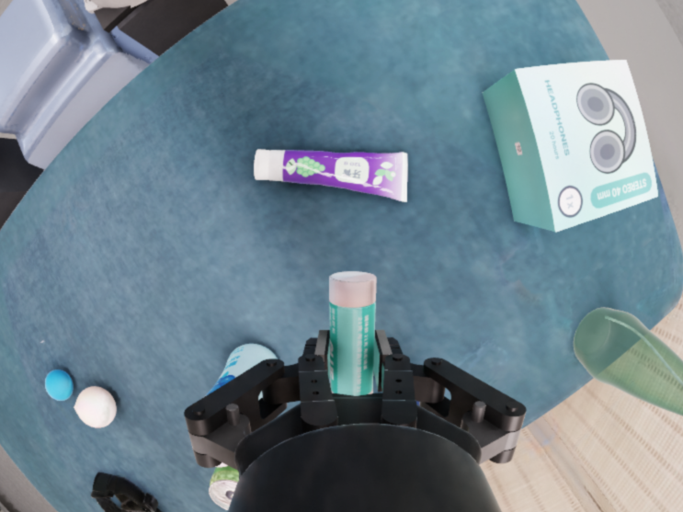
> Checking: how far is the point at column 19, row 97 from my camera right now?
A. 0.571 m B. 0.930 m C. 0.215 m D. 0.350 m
D.
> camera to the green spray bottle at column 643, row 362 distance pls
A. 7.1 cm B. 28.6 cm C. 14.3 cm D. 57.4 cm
B.
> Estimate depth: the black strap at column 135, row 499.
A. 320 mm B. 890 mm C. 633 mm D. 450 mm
D.
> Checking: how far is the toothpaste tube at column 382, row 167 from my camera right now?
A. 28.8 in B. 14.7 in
B.
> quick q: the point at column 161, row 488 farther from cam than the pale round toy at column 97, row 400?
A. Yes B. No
A.
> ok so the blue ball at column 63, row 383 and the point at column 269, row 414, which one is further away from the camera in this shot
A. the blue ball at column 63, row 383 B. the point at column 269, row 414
A.
